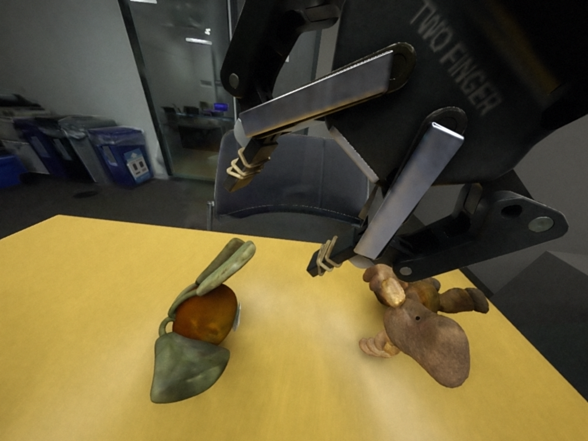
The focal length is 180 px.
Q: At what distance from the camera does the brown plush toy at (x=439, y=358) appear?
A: About 14.1 cm
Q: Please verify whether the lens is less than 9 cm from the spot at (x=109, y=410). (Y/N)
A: N
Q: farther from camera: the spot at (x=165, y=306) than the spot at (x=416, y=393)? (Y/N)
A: Y
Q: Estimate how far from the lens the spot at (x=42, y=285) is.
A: About 26.8 cm
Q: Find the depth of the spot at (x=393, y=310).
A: About 18.7 cm
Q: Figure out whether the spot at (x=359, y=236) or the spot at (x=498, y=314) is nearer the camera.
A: The spot at (x=359, y=236)
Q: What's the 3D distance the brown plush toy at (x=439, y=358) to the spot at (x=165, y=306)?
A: About 32.7 cm
